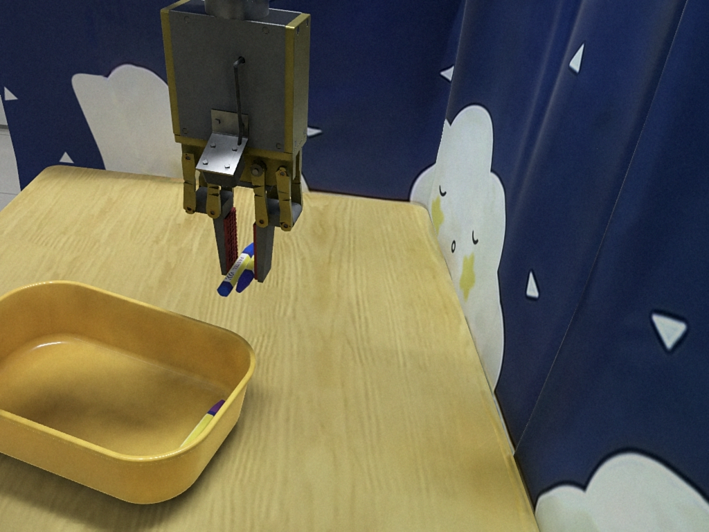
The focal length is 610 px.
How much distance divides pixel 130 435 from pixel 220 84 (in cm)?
29.7

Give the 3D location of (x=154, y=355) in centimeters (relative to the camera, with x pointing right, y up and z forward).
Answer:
(-19.1, -8.5, 57.6)

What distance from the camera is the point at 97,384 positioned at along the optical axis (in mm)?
550

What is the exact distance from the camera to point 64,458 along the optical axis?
1.447 ft

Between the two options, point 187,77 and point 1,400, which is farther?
point 1,400

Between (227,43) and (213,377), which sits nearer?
(227,43)

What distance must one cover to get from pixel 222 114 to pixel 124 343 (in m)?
0.272

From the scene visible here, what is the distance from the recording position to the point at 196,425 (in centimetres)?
52.6

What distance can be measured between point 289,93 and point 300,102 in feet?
0.076

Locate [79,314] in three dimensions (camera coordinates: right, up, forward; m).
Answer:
(-0.266, -0.047, 0.585)

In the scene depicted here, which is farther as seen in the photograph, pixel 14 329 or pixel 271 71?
pixel 14 329

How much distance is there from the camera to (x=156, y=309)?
0.557m

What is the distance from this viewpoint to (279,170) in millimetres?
448

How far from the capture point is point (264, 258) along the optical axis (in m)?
0.503

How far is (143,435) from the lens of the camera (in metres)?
0.508

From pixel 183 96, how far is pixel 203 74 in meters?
0.025

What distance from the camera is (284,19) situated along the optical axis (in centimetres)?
39.7
